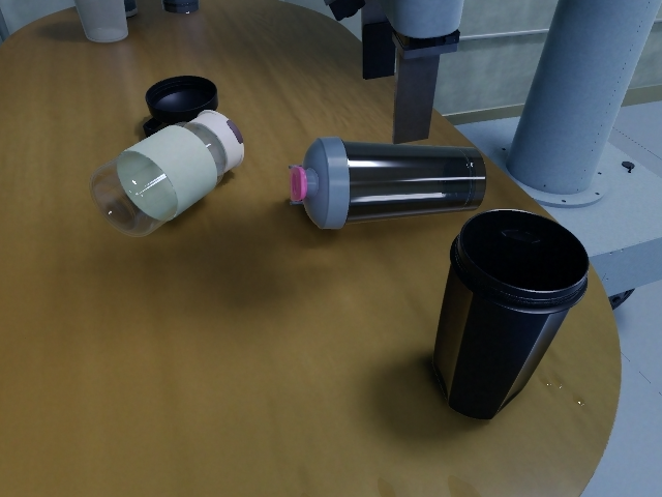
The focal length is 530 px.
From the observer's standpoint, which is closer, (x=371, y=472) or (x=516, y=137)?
(x=371, y=472)

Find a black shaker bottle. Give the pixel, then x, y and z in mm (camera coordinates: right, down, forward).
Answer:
(480, 319), at (93, 44, 330)

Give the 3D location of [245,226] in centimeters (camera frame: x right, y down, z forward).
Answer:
(-9.0, -2.3, 56.5)

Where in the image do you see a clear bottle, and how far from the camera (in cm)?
(181,159), 52.9 cm

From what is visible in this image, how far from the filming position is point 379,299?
492mm

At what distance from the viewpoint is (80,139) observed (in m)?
0.68

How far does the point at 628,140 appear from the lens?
199.5cm

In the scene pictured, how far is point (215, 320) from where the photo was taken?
46.6 cm

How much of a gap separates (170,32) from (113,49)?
116 millimetres

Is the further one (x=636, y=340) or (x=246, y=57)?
(x=636, y=340)

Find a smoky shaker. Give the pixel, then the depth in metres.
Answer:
[382, 170], 0.519 metres

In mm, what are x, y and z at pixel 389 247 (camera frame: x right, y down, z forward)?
(60, 0, 547)

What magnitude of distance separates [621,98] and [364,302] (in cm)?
76.7

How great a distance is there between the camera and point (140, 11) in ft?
3.44

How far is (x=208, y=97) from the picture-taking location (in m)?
0.71

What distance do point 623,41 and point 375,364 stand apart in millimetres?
773

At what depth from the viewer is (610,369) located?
17.33 inches

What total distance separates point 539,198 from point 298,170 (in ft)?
2.35

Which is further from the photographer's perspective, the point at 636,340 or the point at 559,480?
the point at 636,340

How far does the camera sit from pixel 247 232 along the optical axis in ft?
1.83
